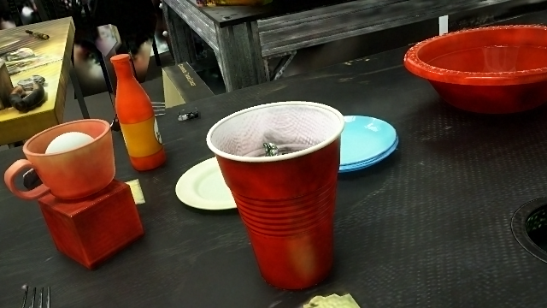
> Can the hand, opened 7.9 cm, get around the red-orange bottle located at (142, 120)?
yep
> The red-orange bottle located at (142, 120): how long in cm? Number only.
8.7
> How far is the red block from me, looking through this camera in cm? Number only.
37.1
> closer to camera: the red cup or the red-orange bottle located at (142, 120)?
red cup
